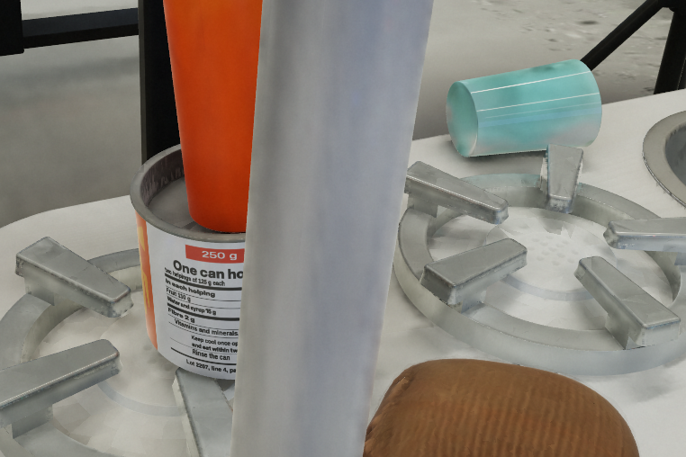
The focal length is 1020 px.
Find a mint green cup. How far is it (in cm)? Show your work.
Position in the image: (510, 125)
Endpoints: (446, 114), (601, 101)
Size in the image = sqrt((601 - 446)^2 + (114 - 101)^2) = 156 px
Physical size ≈ 7.8 cm
Distance = focal length * physical size / size in the image = 1020 * 7.8 / 156 = 51.0 cm
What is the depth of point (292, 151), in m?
0.152
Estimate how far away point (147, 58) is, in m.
0.714
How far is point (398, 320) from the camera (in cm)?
40.4
